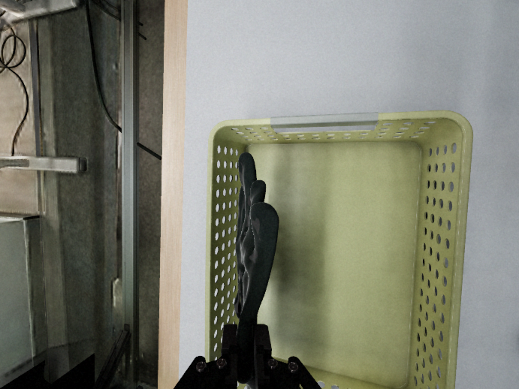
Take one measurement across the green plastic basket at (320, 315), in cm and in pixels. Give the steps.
Actual span ≈ 21.1 cm
Edges: (205, 285), (461, 292)
Span in pixels = √((461 - 205)² + (292 - 285)²) = 256 px
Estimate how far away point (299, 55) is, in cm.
30.3
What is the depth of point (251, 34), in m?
0.320
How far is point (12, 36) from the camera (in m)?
1.393
